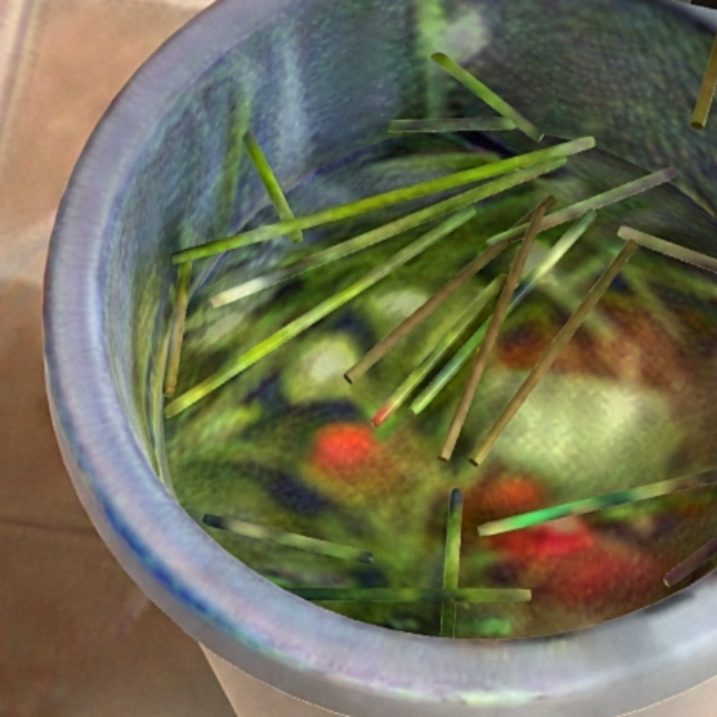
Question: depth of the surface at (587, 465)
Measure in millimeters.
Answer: 1147 millimetres.

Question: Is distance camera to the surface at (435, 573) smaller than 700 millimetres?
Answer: No.

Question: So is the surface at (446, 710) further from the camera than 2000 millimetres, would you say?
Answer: No.

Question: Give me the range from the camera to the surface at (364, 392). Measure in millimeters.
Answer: 1158 millimetres.

